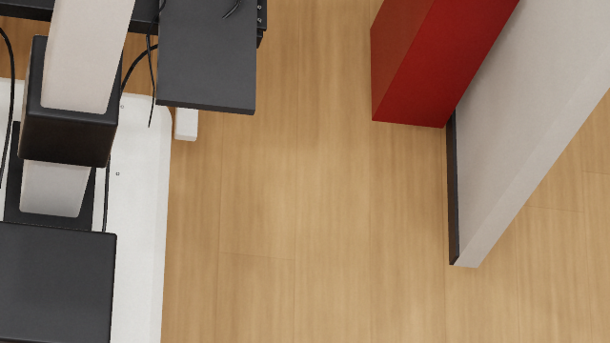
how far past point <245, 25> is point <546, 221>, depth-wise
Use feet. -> 3.1 ft.
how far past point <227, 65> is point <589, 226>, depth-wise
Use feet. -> 3.4 ft.
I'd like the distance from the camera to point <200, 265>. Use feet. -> 14.2 ft.
